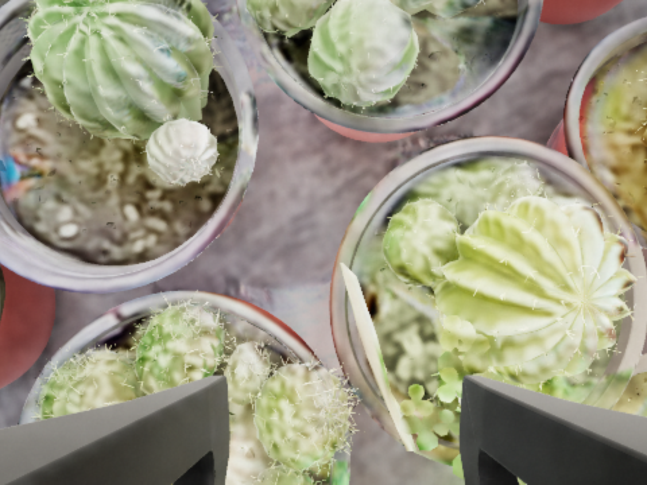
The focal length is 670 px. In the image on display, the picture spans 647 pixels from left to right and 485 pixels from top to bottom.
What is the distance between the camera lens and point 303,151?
33.8cm

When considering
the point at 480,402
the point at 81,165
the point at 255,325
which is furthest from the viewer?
the point at 81,165

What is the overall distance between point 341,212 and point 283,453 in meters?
0.147

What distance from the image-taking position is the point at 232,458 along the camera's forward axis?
0.769 feet

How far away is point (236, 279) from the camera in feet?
1.092

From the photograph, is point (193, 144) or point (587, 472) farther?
point (193, 144)

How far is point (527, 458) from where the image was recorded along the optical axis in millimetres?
79

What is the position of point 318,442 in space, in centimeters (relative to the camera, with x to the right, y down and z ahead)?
(-0.1, 6.4, 21.2)

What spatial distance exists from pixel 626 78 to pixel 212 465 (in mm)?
239

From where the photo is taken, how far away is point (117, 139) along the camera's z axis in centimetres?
26.6

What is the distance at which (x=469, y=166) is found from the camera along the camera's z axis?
0.246 metres

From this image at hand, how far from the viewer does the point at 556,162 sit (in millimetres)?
242

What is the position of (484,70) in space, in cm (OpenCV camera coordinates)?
(6.1, -6.6, 25.4)

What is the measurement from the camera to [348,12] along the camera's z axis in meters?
0.224

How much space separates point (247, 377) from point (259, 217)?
12.6cm

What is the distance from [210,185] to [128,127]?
5.0 cm

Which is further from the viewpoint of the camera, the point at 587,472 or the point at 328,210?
the point at 328,210
